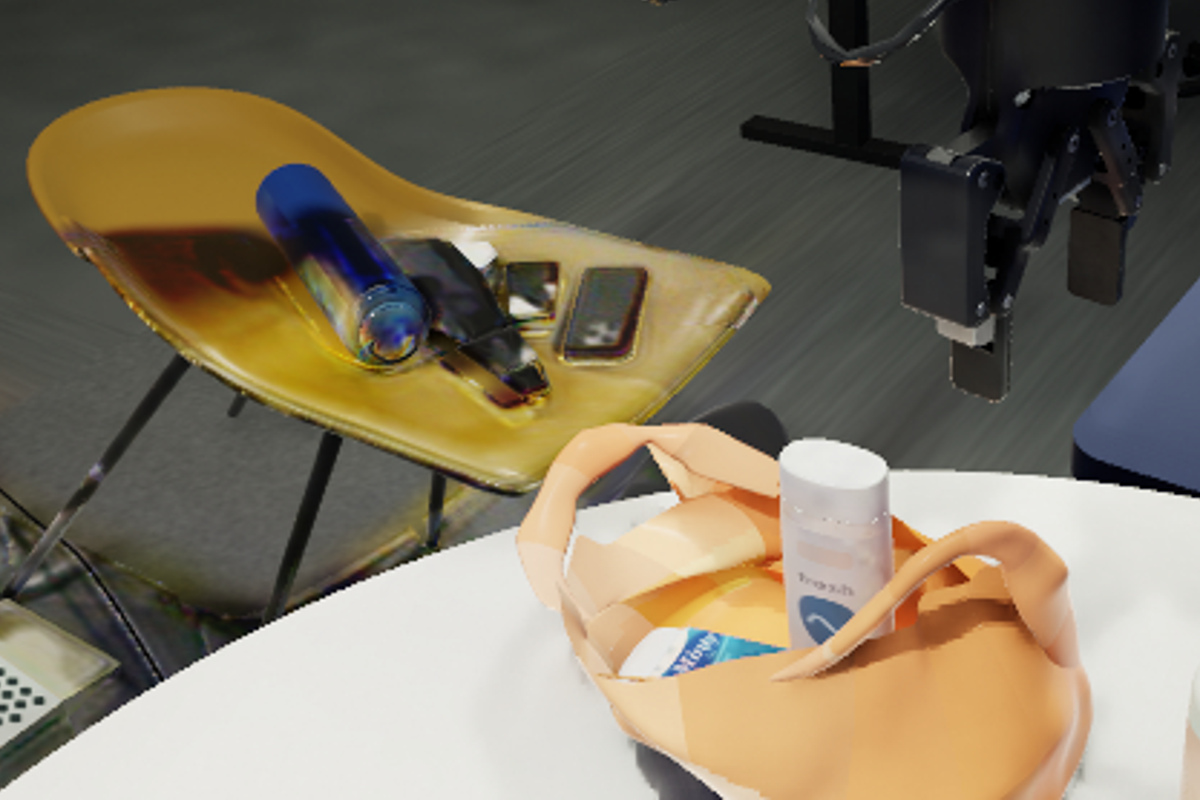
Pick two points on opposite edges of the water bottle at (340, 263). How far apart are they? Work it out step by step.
Physical span ≈ 8.5 cm
Edge pixels: (306, 287), (376, 240)
Span in pixels = √((376 - 306)² + (287 - 240)²) = 84 px
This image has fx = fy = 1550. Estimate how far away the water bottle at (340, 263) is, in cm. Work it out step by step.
Distance from the camera = focal length × physical span / span in pixels = 1550 × 8.5 / 84 = 156.8 cm
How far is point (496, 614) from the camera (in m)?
0.755
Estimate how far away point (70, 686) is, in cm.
214.7
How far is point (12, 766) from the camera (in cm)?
205.7
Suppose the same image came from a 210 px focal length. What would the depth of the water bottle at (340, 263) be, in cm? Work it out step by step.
Distance from the camera = focal length × physical span / span in pixels = 210 × 8.5 / 84 = 21.2 cm
